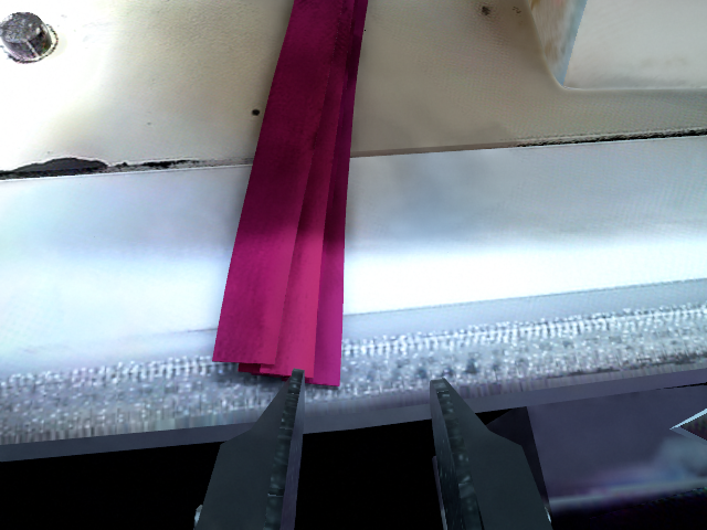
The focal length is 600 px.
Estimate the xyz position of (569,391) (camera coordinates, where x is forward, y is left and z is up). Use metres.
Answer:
(0.255, -0.091, -0.054)

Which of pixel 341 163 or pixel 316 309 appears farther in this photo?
pixel 341 163

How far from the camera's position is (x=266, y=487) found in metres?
0.105

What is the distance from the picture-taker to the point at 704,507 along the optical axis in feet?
1.680

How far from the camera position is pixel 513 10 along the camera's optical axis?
325 millimetres

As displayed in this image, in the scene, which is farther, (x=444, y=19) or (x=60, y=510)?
(x=60, y=510)

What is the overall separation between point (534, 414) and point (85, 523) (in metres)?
0.699

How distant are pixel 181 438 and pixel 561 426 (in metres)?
0.404

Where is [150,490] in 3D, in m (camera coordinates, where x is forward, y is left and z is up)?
(0.913, 0.307, -0.342)

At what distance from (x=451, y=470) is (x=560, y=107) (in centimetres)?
23.4

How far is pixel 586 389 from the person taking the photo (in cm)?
25.6

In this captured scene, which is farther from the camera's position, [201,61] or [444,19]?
[444,19]

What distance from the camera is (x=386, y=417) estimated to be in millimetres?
252

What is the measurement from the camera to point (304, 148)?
10.35 inches

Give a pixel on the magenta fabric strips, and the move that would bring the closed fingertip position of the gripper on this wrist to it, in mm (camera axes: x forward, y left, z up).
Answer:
[260, 272], offset (88, 40, 27)

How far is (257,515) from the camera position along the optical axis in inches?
3.92

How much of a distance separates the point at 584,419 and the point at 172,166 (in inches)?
17.49

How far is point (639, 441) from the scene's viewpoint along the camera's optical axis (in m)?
0.545
